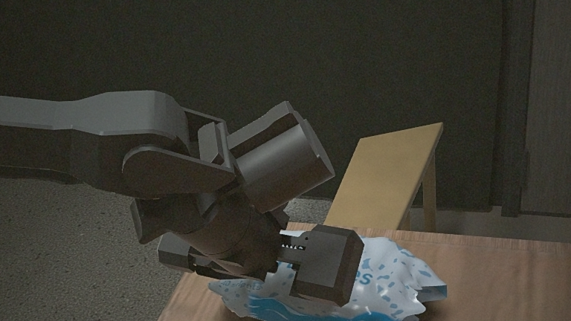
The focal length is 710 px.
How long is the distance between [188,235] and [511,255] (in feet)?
1.34

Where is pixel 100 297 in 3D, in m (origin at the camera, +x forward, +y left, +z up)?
(2.086, 0.539, -0.401)

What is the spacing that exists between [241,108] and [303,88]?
21.6 centimetres

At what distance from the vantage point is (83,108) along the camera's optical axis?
494 millimetres

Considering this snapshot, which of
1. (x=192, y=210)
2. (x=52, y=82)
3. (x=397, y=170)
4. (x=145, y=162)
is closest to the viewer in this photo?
(x=145, y=162)

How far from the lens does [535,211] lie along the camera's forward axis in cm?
212.6

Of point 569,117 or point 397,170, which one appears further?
point 569,117

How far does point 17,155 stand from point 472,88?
1629 millimetres

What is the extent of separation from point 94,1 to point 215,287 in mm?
1633

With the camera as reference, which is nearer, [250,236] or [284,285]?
[250,236]

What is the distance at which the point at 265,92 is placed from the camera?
7.035ft

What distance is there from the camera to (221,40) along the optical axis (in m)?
2.08

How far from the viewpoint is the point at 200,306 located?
775 mm

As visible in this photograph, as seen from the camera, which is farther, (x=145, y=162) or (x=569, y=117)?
(x=569, y=117)

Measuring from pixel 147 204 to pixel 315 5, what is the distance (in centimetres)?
149.2

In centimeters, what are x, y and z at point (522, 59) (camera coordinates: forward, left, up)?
(185.9, -61.6, 26.4)

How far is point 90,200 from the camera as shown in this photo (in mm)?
2517

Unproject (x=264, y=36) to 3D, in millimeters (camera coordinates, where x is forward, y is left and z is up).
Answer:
(2035, 60, 355)

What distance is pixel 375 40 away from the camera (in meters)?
1.95

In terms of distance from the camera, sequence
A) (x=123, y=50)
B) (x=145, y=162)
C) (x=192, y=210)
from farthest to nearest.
(x=123, y=50)
(x=192, y=210)
(x=145, y=162)

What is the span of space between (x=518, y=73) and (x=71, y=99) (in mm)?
1420

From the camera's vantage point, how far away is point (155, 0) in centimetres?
208.3

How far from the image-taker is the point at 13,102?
1.599 ft
